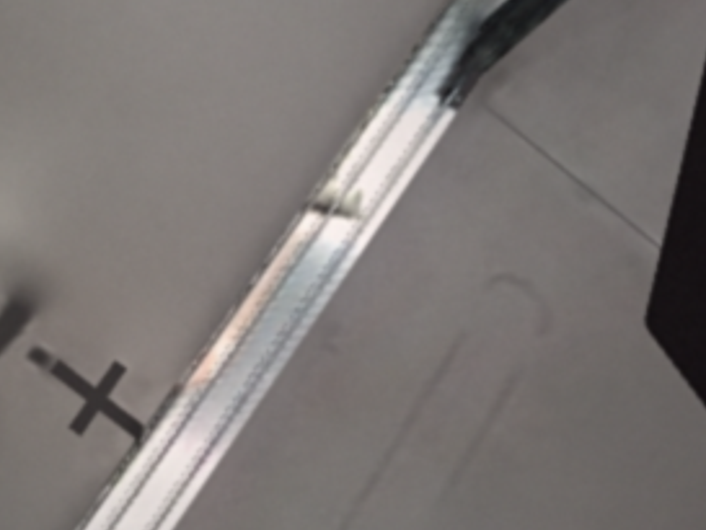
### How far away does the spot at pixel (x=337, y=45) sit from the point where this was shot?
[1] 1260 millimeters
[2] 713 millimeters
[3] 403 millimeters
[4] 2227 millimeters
1

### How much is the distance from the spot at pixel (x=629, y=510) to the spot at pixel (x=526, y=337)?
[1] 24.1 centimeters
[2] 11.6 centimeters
1

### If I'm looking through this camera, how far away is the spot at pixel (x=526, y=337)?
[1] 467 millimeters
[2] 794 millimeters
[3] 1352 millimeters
3

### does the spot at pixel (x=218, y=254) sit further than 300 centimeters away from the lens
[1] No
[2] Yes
1

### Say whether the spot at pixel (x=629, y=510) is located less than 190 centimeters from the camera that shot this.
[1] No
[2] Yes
2

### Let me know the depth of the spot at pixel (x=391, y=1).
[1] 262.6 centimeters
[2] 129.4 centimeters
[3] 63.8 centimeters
2

